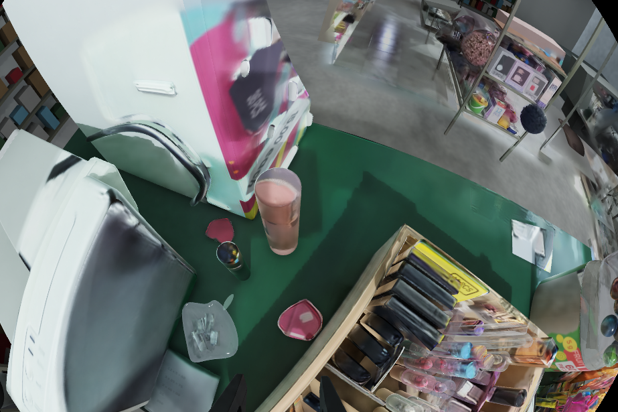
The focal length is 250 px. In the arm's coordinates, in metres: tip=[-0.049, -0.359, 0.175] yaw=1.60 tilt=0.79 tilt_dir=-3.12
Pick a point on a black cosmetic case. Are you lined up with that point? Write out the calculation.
Black cosmetic case: pixel (369, 346)
Going straight down, the gripper lands at: (290, 346)
Offset right in the image ≈ 0.069 m
Offset up in the image ≈ 0.004 m
Image right, in the arm's axes = (cos(yaw), sin(yaw)) = (cos(1.60), sin(1.60)) = (-0.029, 1.000)
Image up, in the arm's axes = (-sin(yaw), cos(yaw)) = (-1.000, -0.029)
Move = offset right × image right + offset up × image up = 0.069 × (-0.029, 1.000) + 0.004 × (-1.000, -0.029) = (-0.006, 0.069) m
Target = tip + move = (-0.049, -0.359) + (-0.006, 0.069) = (-0.055, -0.290) m
Length of the move = √((-0.006)² + 0.069²) = 0.069 m
Lined up (within 0.02 m)? 0.069 ≥ 0.02, so no
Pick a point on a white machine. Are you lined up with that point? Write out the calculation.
White machine: pixel (29, 255)
Going straight down, the gripper lands at: (290, 346)
Offset right in the image ≈ -0.197 m
Offset up in the image ≈ 0.045 m
Image right, in the arm's axes = (cos(yaw), sin(yaw)) = (cos(1.60), sin(1.60)) = (-0.029, 1.000)
Image up, in the arm's axes = (-sin(yaw), cos(yaw)) = (-1.000, -0.029)
Move = offset right × image right + offset up × image up = -0.197 × (-0.029, 1.000) + 0.045 × (-1.000, -0.029) = (-0.039, -0.198) m
Target = tip + move = (-0.049, -0.359) + (-0.039, -0.198) = (-0.088, -0.557) m
Length of the move = √((-0.039)² + (-0.198)²) = 0.202 m
Lined up (within 0.02 m)? 0.202 ≥ 0.02, so no
